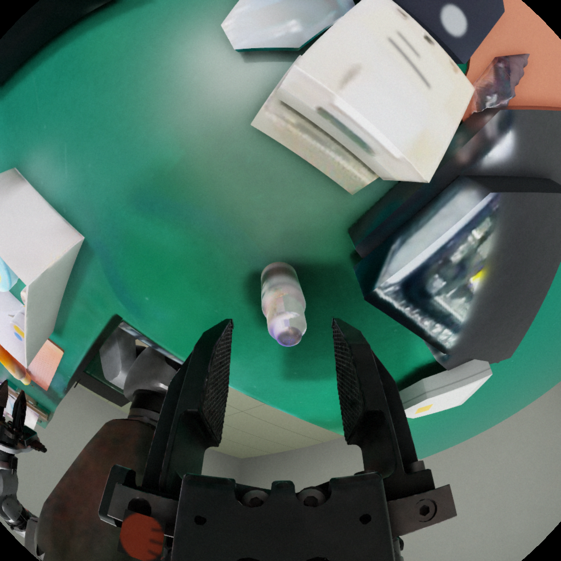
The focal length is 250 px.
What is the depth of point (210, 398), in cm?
7.0
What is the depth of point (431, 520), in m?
0.029
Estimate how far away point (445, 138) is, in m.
0.068
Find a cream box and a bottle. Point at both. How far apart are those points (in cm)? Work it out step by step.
Cream box: at (395, 78), depth ≈ 5.7 cm
Bottle: at (283, 315), depth ≈ 10.5 cm
Offset in the image plane ≈ 8.6 cm
Depth offset = 10.5 − 5.7 = 4.8 cm
Total distance = √(offset in the image plane² + depth offset²) = √(8.6² + 4.8²) = 9.8 cm
